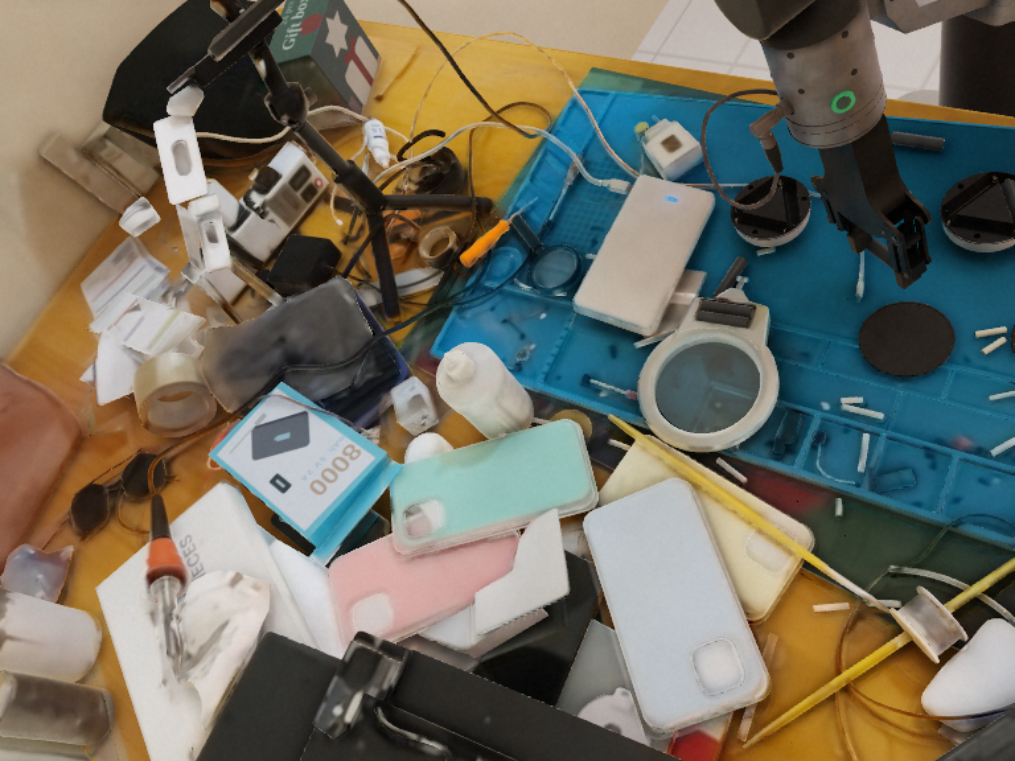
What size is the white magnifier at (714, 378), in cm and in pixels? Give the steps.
Real size ≈ 13.7 cm
Edges: (665, 442), (769, 309)
Size in the image = √((769 − 665)² + (442 − 309)²) = 169 px
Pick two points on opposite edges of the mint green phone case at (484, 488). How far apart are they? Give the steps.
Real size ≈ 17.5 cm
Edges: (391, 513), (589, 461)
Size in the image = √((589 − 391)² + (513 − 461)²) = 205 px
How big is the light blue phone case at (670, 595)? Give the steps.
Real size ≈ 16.8 cm
Edges: (635, 493), (713, 717)
Size in the image = √((713 − 635)² + (717 − 493)²) = 237 px
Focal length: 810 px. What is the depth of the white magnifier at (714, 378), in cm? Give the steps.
Distance from the camera = focal length × real size ÷ size in the image = 810 × 13.7 ÷ 169 = 65.7 cm
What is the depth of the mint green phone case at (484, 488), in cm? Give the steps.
Distance from the camera = focal length × real size ÷ size in the image = 810 × 17.5 ÷ 205 = 69.1 cm
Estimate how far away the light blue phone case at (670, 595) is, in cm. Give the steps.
Distance from the camera = focal length × real size ÷ size in the image = 810 × 16.8 ÷ 237 = 57.4 cm
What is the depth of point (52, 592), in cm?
85.4
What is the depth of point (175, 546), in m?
0.72
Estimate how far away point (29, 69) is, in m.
1.03
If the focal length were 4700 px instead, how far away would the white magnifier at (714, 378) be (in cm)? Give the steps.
Distance from the camera = focal length × real size ÷ size in the image = 4700 × 13.7 ÷ 169 = 381.0 cm
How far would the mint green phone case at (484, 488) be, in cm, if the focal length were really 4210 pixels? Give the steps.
Distance from the camera = focal length × real size ÷ size in the image = 4210 × 17.5 ÷ 205 = 359.4 cm
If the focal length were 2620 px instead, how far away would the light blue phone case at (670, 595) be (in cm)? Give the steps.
Distance from the camera = focal length × real size ÷ size in the image = 2620 × 16.8 ÷ 237 = 185.7 cm
